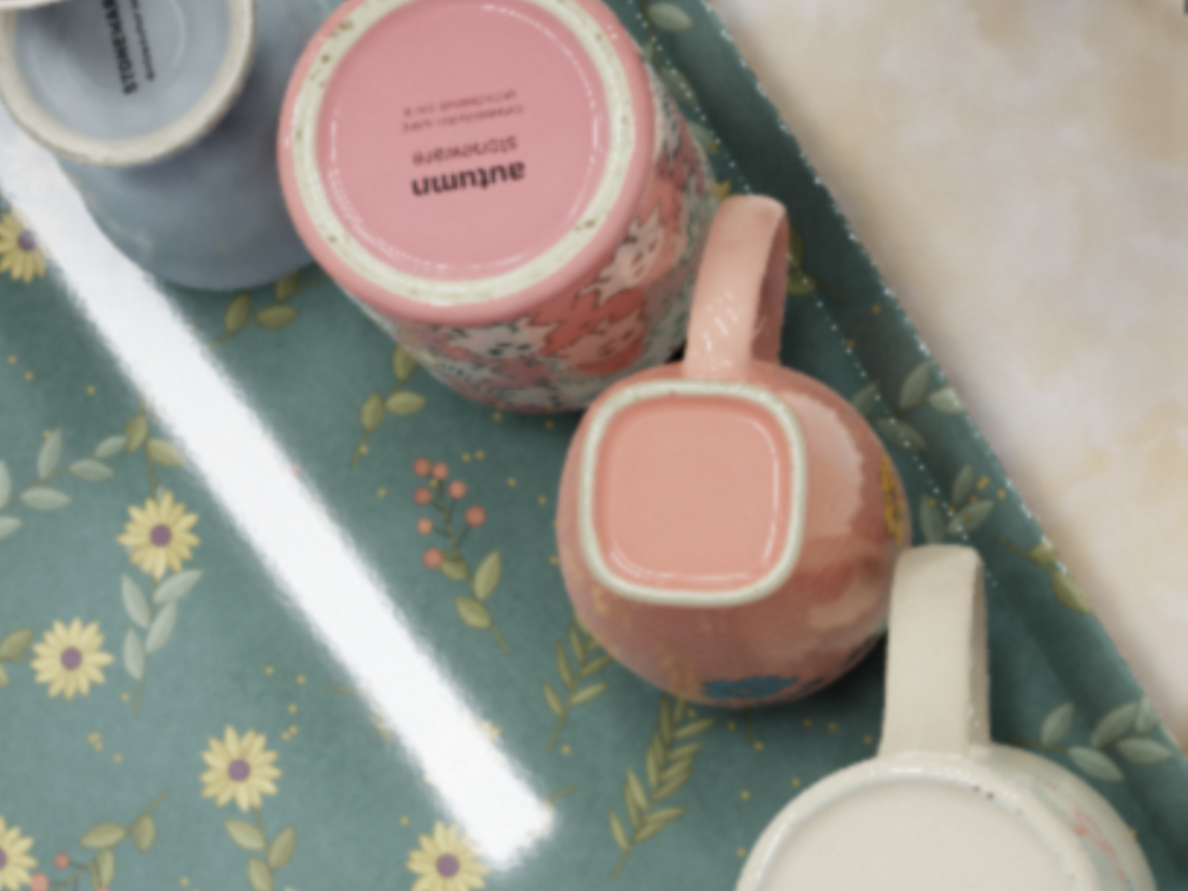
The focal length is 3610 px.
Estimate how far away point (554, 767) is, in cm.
89.6
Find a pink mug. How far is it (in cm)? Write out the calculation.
Location: (729, 505)
Edges: (556, 537), (855, 408)
Apparent span = √((855 - 556)² + (537 - 408)²) = 326 px
True span ≈ 7.6 cm
Depth = focal length × true span / apparent span = 3610 × 7.6 / 326 = 84.2 cm
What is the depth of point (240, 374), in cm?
93.0
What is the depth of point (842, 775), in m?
0.74
